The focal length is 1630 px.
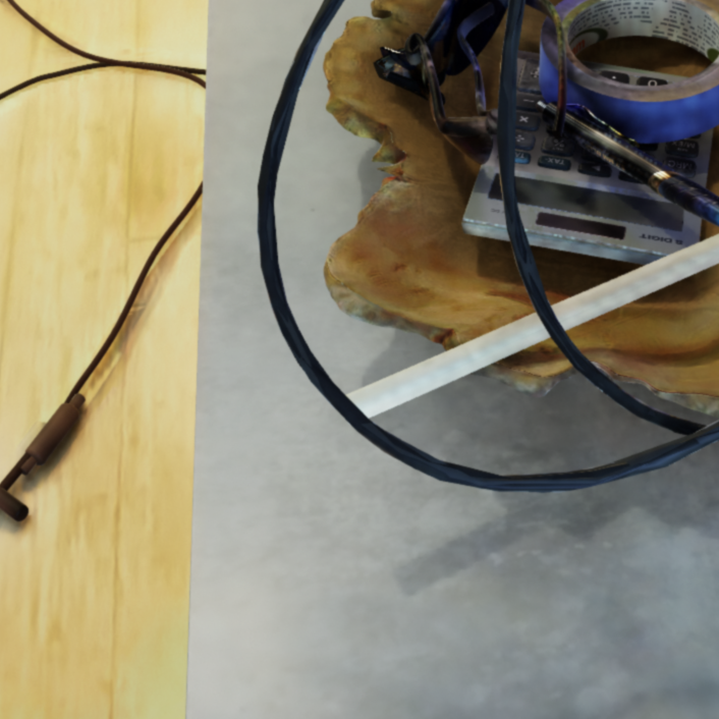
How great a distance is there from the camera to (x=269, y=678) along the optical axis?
60.4 cm

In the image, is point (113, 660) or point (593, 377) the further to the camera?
point (113, 660)

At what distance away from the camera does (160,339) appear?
68.79 inches

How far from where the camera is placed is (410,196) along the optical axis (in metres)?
0.699

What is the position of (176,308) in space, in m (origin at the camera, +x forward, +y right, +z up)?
(1.775, -0.200, 0.056)

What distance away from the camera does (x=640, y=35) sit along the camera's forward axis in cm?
78.2

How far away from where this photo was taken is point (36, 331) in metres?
1.773

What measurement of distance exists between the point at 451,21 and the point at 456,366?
216mm

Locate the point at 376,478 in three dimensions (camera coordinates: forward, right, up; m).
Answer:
(0.659, 0.007, -0.048)

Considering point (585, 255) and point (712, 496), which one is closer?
point (712, 496)

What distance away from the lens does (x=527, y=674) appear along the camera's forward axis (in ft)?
1.952

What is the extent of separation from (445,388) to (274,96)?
21.4cm

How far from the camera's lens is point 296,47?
84.5 centimetres

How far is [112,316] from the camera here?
177.7 cm

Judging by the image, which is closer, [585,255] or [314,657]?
[314,657]

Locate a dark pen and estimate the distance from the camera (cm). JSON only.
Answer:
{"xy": [620, 151], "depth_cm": 69.1}

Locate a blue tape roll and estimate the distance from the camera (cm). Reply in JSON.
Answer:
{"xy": [630, 105], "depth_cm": 71.0}

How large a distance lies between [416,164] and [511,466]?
145 mm

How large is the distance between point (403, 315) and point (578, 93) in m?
0.148
